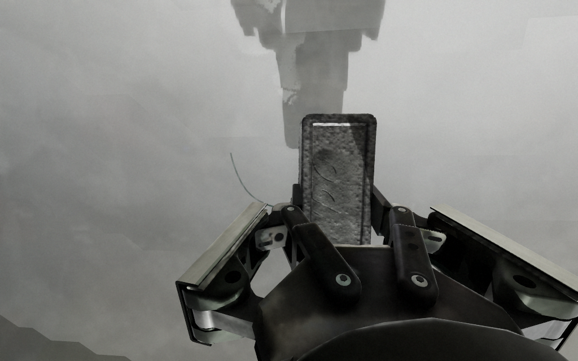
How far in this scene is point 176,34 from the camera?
0.734 feet

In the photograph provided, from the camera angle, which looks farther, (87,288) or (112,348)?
(112,348)

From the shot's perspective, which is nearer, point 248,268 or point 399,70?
point 248,268

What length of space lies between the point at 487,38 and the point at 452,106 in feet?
0.21

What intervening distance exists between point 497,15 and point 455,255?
22.9 centimetres

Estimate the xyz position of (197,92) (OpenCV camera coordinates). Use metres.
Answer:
(-0.099, -0.095, 0.237)

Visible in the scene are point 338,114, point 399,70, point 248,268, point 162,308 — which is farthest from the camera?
point 162,308

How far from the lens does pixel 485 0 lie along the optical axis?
7.74 inches

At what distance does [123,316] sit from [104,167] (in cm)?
23.3

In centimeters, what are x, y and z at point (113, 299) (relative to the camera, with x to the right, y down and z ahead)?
(-26.1, 17.7, 32.7)

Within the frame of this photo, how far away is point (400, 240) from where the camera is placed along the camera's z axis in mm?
93

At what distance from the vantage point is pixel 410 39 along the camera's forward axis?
20.9 cm

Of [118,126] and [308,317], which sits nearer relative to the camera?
[308,317]

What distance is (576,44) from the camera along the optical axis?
200mm

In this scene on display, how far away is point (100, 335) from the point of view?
0.35 meters

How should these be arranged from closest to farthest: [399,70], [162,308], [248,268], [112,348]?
[248,268]
[399,70]
[162,308]
[112,348]

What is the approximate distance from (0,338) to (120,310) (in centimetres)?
24.3

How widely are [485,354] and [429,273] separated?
1.75 inches

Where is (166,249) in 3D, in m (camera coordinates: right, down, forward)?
(-0.165, 0.092, 0.295)

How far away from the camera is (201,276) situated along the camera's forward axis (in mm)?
76

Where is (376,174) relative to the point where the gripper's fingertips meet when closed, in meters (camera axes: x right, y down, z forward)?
(0.064, -0.018, 0.072)

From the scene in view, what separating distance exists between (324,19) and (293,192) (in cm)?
17.5

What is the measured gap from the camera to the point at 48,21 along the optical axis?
0.23m

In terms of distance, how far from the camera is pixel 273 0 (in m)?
0.21

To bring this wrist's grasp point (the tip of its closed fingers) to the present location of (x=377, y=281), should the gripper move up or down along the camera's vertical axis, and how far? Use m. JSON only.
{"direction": "down", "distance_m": 0.027}

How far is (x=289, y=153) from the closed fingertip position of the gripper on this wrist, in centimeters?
9.1

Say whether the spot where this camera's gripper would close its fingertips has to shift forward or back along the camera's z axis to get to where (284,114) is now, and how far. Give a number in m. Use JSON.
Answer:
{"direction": "forward", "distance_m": 0.063}
